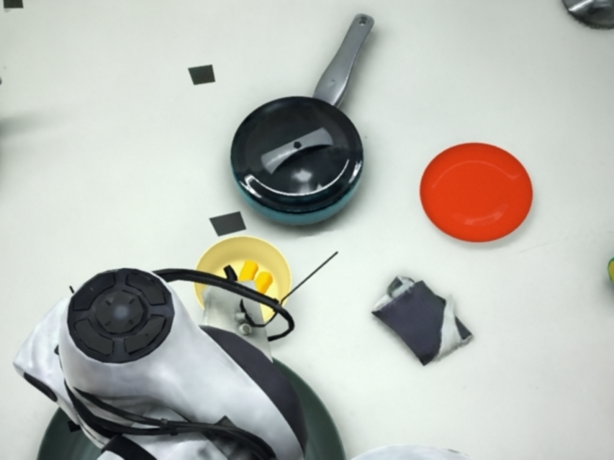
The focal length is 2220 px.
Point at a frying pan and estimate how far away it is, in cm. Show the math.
Location: (271, 156)
Edge pixels: (230, 153), (363, 153)
Span in the image = 363 - 230 = 133 px
Physical span: about 11.3 cm
Distance = focal length * physical span / span in the image = 2220 * 11.3 / 133 = 188.6 cm
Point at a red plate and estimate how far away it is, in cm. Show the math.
Location: (474, 200)
Edge pixels: (419, 192), (532, 192)
Span in the image = 532 - 419 = 113 px
Physical span: about 9.7 cm
Distance = focal length * physical span / span in the image = 2220 * 9.7 / 113 = 190.6 cm
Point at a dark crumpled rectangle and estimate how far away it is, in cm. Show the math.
Location: (422, 318)
Edge pixels: (391, 283), (454, 347)
Span in the image = sqrt((454 - 391)^2 + (347 - 283)^2) = 90 px
Physical span: about 7.6 cm
Distance = focal length * physical span / span in the image = 2220 * 7.6 / 90 = 187.5 cm
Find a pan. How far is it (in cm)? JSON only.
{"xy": [353, 43], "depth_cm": 194.9}
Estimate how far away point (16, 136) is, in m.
1.934
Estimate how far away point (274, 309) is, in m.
1.565
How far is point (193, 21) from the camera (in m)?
1.984
